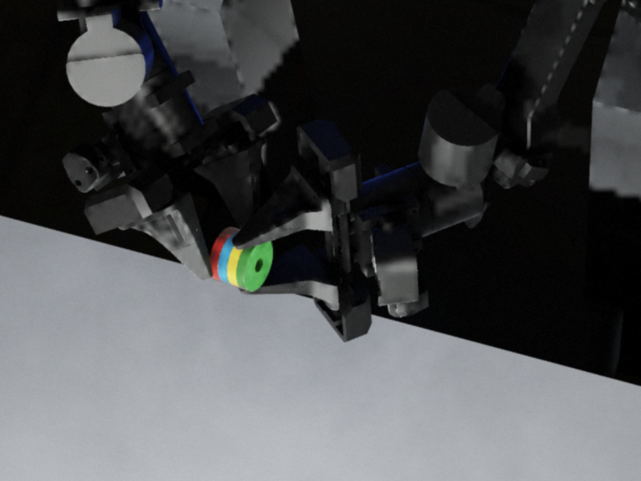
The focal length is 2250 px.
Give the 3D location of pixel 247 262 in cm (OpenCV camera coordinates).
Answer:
(-5.5, 1.7, 171.0)

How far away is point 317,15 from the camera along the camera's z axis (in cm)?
267.3

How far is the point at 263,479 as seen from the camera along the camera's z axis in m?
1.94

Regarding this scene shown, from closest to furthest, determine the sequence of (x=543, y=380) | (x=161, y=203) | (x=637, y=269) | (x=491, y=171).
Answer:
(x=161, y=203)
(x=491, y=171)
(x=543, y=380)
(x=637, y=269)

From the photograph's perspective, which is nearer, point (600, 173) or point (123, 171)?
point (123, 171)

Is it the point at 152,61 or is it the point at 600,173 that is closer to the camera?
the point at 152,61

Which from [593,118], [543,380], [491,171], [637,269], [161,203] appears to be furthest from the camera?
[637,269]

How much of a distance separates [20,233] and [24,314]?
0.08 meters

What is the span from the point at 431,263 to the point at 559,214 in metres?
0.16

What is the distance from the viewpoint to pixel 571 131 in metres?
2.59

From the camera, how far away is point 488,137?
66.59 inches

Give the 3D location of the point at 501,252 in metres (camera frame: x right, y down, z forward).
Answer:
(0.204, 0.013, 2.540)

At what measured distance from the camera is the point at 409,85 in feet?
8.62

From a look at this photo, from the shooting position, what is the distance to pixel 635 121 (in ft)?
6.74

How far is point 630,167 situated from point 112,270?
0.51m

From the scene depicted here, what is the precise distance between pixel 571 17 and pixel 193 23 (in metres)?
0.56

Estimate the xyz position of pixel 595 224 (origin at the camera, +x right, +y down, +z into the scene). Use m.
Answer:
(0.283, -0.016, 2.313)

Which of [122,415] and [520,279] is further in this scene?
[520,279]

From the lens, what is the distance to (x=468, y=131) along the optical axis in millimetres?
1693

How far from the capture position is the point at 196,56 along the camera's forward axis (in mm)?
2225

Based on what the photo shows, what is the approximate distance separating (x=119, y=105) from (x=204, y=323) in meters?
0.35

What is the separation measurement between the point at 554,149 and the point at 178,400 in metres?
0.77

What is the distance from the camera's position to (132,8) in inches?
64.94
